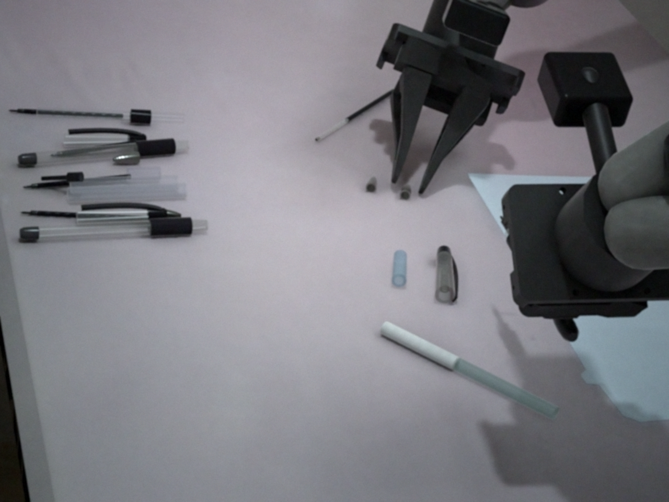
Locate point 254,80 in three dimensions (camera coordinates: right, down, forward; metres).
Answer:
(-0.064, -0.136, 1.468)

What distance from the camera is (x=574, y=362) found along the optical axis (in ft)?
3.781

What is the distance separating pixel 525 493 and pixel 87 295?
1.016ft

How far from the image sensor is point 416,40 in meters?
1.313

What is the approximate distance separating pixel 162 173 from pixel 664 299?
1.469 feet

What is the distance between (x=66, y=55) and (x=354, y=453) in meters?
0.552

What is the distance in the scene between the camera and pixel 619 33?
5.403 ft

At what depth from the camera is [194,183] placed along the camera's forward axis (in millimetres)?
1303

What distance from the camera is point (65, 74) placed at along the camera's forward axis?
56.55 inches

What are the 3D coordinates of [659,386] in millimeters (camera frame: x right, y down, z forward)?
(200, 83, 1136)

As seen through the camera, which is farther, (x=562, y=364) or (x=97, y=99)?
(x=97, y=99)

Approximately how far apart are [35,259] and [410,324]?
0.801 ft

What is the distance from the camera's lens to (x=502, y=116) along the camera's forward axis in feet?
4.797

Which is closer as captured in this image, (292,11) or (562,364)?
(562,364)

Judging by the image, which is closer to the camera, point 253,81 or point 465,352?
point 465,352

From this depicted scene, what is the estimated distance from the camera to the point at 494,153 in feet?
4.599

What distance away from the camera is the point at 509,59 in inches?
61.62
